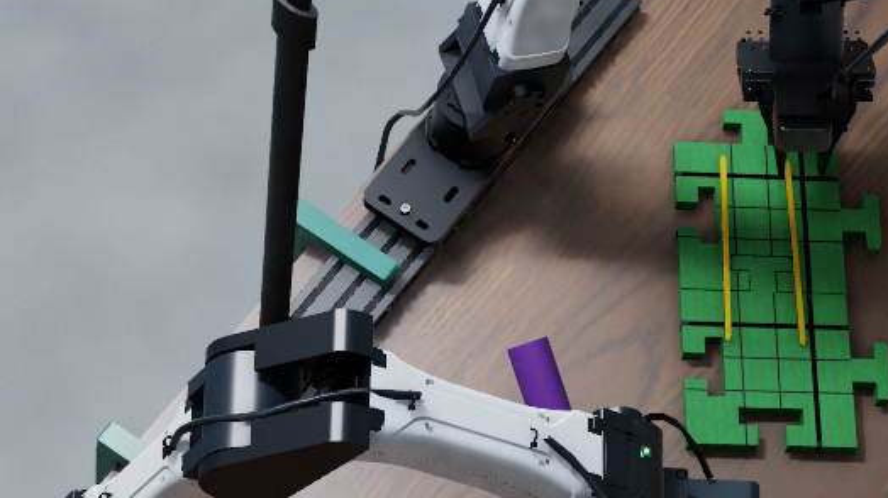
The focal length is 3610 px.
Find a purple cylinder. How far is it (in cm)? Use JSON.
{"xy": [531, 359], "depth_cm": 258.7}
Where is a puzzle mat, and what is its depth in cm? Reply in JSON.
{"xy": [693, 168], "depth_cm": 284.6}
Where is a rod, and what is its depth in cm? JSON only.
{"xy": [787, 166], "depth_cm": 285.1}
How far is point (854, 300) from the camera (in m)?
2.820
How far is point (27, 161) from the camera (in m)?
3.636
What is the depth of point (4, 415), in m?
3.494
